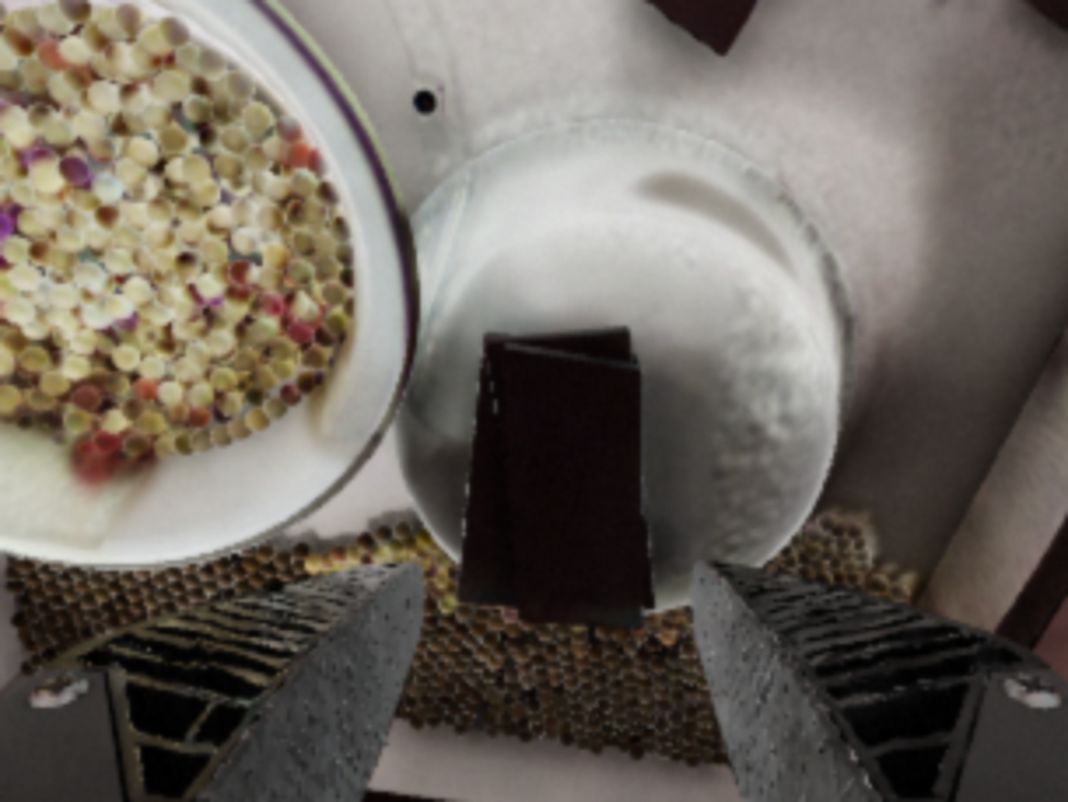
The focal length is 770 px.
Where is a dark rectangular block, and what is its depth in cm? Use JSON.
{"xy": [576, 569], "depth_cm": 13.7}
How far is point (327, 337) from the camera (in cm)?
14.3
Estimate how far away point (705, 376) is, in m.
0.13
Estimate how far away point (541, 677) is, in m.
0.21
